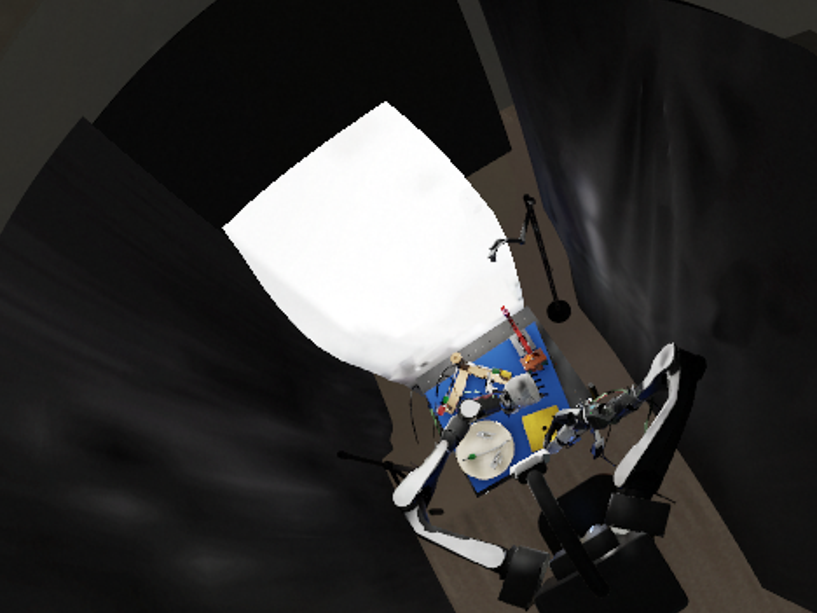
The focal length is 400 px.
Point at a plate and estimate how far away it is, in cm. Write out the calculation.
Location: (465, 447)
Endpoints: (471, 474), (502, 424)
Apparent span = sqrt((502 - 471)**2 + (474 - 424)**2) = 59 px
Real span ~ 19.7 cm
Depth = focal length * real span / apparent span = 400 * 19.7 / 59 = 133.6 cm
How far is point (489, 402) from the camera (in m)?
1.07
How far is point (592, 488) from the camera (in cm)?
160.4
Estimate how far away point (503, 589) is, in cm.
73.8
